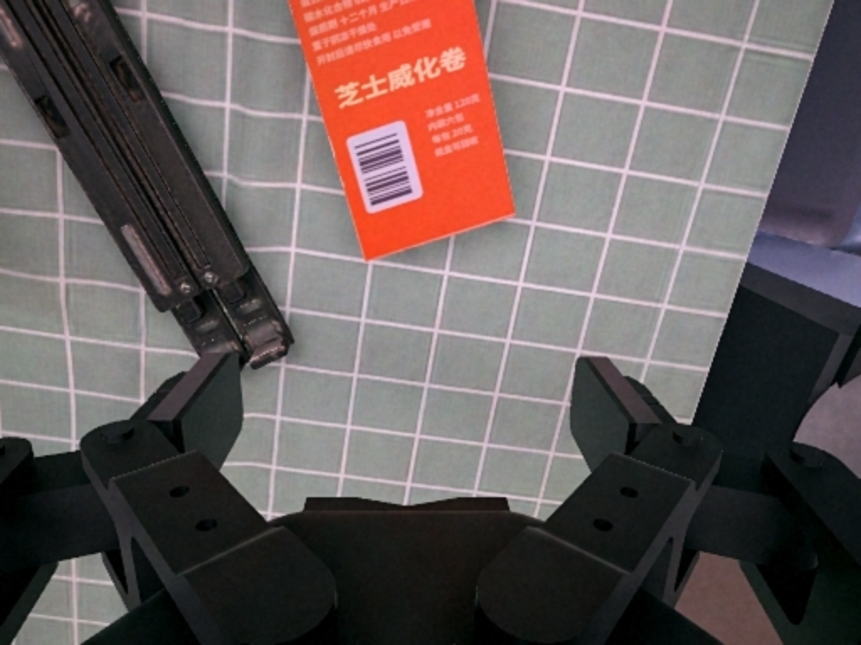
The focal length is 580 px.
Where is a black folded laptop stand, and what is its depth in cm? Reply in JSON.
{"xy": [184, 242], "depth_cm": 33.2}
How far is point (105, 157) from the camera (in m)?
0.315
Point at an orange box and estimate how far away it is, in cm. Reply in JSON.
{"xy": [429, 135], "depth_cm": 28.4}
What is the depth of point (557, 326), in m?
0.371
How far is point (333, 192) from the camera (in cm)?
33.9
